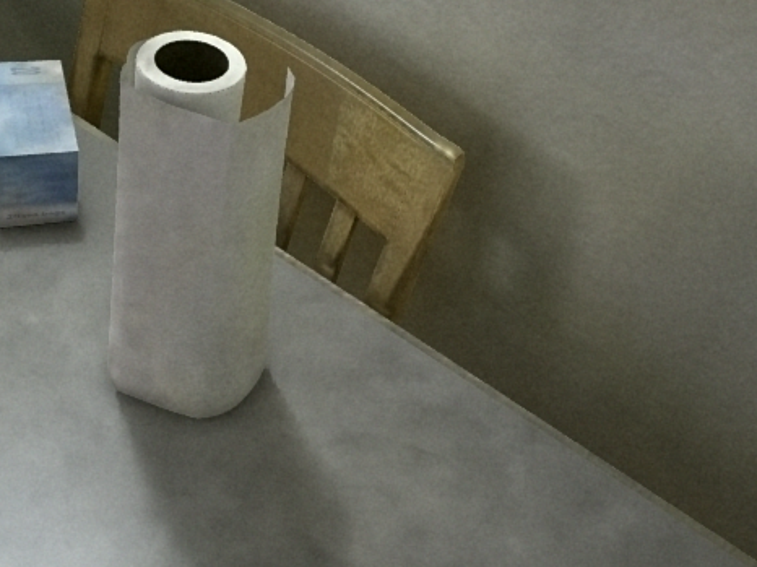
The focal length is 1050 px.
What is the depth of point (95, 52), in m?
1.018
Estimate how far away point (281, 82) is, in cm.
92.8
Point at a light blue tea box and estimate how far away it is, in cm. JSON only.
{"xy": [21, 174], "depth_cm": 84.3}
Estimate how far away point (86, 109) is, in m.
1.046
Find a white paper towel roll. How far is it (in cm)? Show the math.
Location: (173, 255)
Endpoints: (115, 216), (275, 232)
Size in the image = √((275 − 115)² + (232 − 216)²) = 161 px
Actual size ≈ 10.4 cm
Distance from the camera = focal length × actual size ÷ size in the image = 1050 × 10.4 ÷ 161 = 67.8 cm
